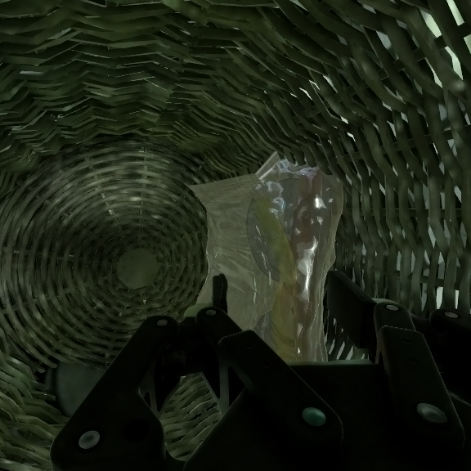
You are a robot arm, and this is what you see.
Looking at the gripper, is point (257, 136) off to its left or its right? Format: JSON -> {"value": "left"}
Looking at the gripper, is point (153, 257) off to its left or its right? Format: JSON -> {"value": "left"}
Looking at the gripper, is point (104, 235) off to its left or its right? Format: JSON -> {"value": "left"}
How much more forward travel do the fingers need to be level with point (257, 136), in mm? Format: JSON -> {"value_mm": 13}
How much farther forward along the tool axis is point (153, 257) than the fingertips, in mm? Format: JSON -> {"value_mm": 44}
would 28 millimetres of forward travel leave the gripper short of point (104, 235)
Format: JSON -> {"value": true}
